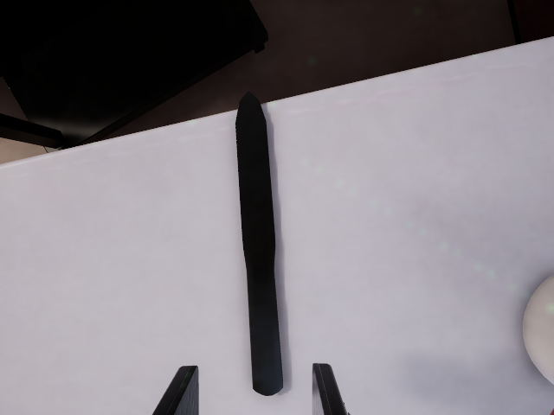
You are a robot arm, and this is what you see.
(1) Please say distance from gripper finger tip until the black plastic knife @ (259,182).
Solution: about 9.7 centimetres
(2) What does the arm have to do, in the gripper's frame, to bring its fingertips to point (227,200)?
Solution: 1.8 centimetres to the left, then 6.5 centimetres up, then 6.6 centimetres forward
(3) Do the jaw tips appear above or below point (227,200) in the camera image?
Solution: below
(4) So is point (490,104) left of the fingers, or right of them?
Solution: right
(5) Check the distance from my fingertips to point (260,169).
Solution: about 10.3 centimetres
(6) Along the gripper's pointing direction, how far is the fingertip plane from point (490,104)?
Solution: about 6.3 centimetres
